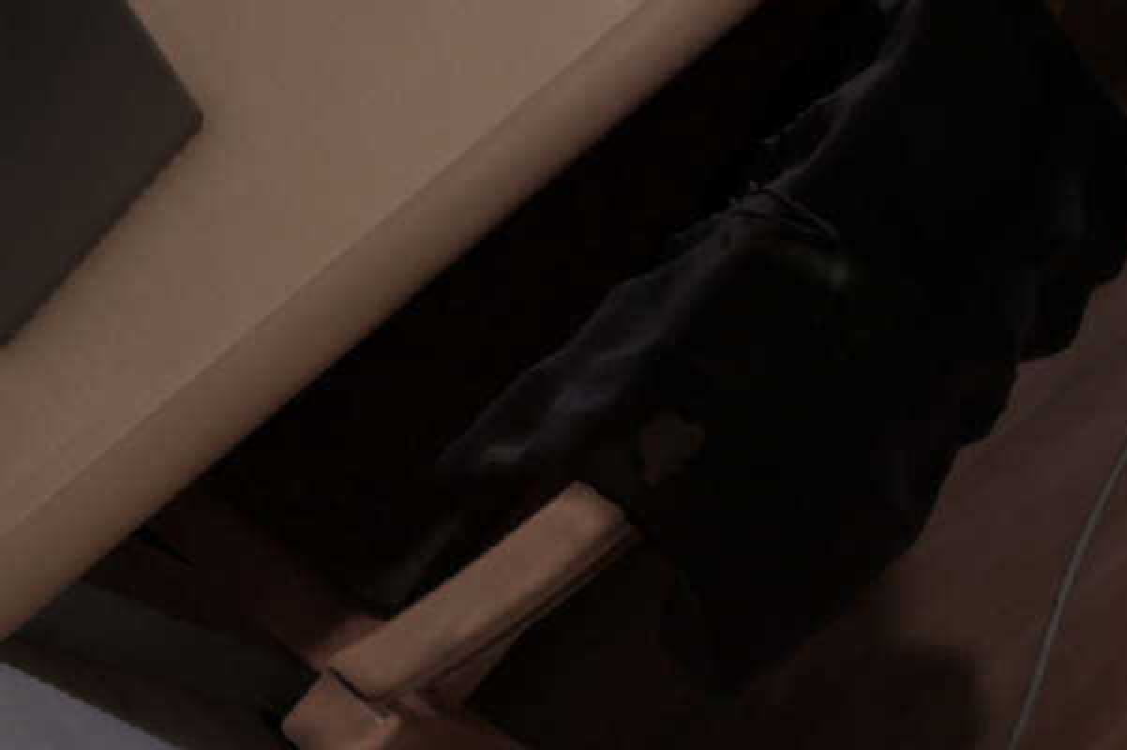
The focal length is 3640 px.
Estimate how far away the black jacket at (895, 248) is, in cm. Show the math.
Physical size ~ 23.5 cm
Opposite edges: (643, 538), (1076, 43)
Size in pixels = sqrt((1076 - 643)**2 + (538 - 43)**2) = 658 px
Distance from the camera = focal length * physical size / size in pixels = 3640 * 23.5 / 658 = 130.0 cm
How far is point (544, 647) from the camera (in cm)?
216.4
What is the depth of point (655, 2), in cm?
141.3
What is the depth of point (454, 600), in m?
1.279
